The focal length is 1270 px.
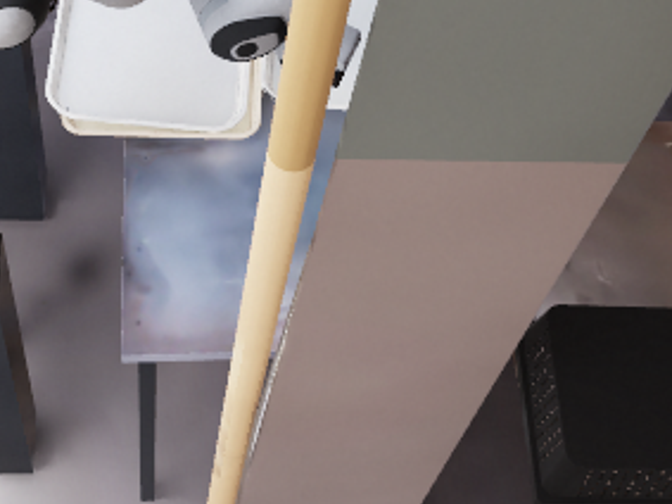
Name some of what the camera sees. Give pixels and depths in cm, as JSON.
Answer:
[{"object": "black crate", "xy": [642, 381], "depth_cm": 181.0}]

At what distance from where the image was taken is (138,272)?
6.886 feet

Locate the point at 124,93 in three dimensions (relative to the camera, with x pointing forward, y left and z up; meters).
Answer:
(2.259, 0.372, 0.276)

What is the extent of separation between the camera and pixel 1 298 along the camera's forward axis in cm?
210.1

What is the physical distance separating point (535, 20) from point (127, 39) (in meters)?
1.327

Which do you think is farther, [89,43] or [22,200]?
[22,200]

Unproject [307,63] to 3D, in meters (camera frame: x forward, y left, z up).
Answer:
(1.129, 0.025, 0.164)

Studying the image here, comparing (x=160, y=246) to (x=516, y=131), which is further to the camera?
(x=160, y=246)

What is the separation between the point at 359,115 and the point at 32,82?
5.240 ft

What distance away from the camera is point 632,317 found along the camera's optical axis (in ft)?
6.124

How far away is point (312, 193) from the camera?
86.50 inches

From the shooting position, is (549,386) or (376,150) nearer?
(376,150)

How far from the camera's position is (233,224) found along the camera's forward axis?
84.90 inches

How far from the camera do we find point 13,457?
2.581 metres

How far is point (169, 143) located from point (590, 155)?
1.074 meters

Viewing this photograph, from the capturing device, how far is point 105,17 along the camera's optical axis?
2341 millimetres

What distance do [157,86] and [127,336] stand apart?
490 millimetres

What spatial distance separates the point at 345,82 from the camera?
7.507 ft
